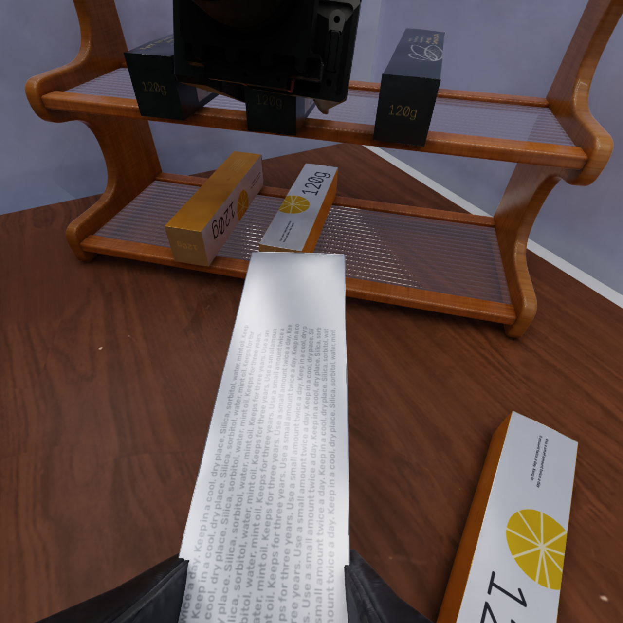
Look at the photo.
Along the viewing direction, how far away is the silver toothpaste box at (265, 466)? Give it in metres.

0.102 m

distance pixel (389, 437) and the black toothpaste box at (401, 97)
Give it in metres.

0.250 m

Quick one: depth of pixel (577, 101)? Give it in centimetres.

30.8 cm

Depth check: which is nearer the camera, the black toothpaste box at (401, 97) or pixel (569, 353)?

the black toothpaste box at (401, 97)

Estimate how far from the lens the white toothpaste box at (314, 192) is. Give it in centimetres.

41.8 cm

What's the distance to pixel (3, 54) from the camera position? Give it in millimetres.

426 mm

